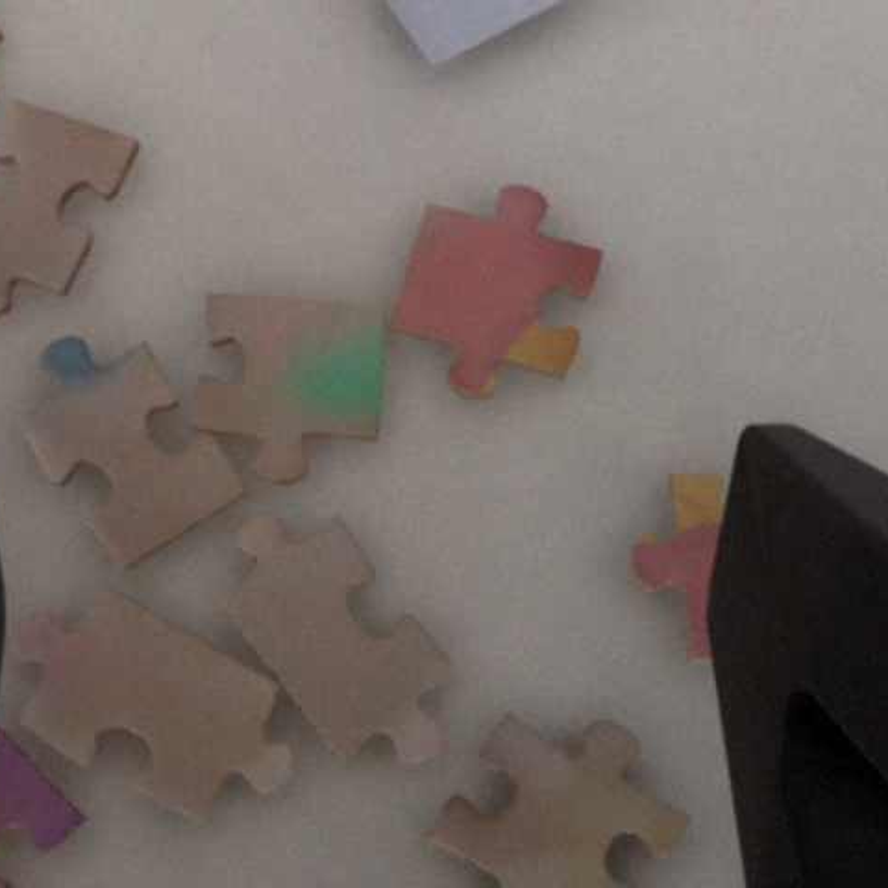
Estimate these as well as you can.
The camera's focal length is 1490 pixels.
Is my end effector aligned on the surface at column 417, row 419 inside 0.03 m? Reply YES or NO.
NO.
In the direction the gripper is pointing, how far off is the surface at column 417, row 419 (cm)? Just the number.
6.7
